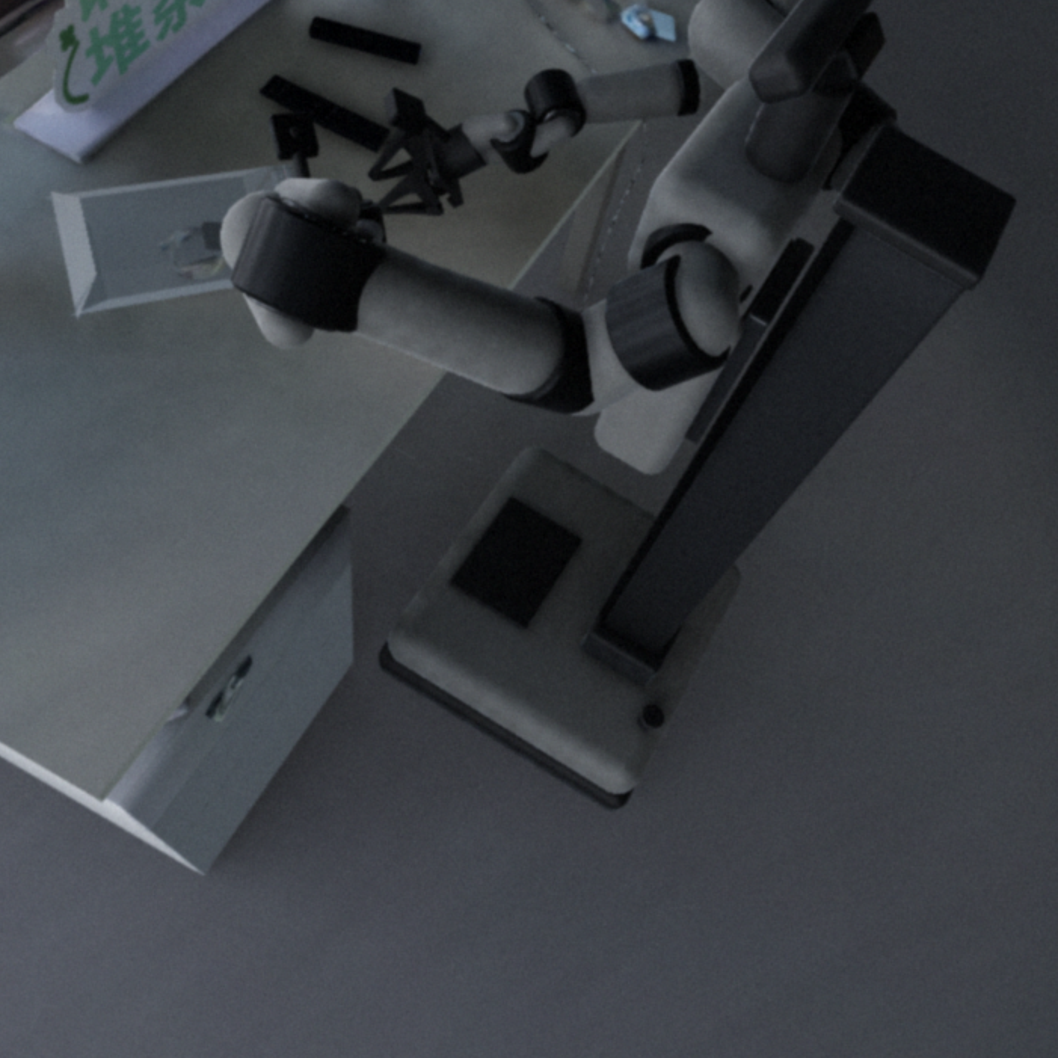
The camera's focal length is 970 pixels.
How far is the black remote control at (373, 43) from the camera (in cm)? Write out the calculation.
Actual size ≈ 15.3 cm
Endpoints: (309, 26), (419, 55)
Size in pixels = sqrt((419 - 309)^2 + (55 - 26)^2) = 114 px
Depth = focal length * actual size / size in pixels = 970 * 15.3 / 114 = 130.2 cm
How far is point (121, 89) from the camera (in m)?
1.223
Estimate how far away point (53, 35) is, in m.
1.081
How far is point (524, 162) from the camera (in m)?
1.146
